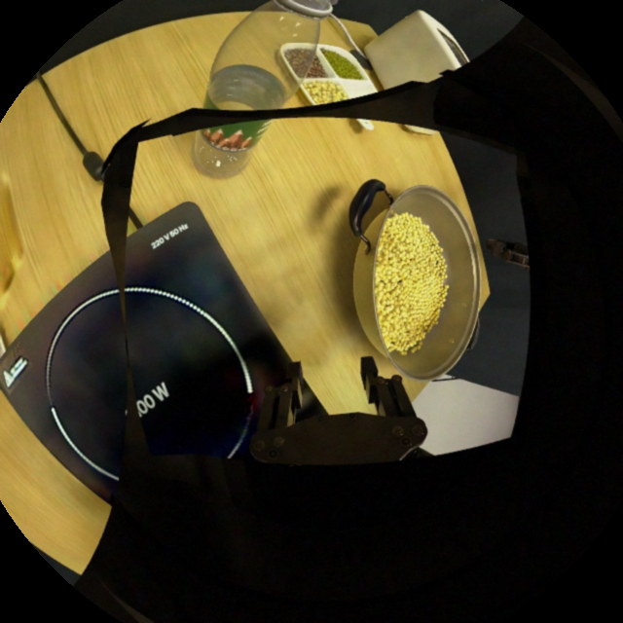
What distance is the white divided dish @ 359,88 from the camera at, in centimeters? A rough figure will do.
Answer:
31
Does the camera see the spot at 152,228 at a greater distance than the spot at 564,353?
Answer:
Yep.
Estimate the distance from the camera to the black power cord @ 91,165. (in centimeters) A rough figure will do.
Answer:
15
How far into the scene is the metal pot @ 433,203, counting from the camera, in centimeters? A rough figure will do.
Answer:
33
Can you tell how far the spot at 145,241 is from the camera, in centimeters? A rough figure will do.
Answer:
17
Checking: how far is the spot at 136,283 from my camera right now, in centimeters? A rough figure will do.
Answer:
17
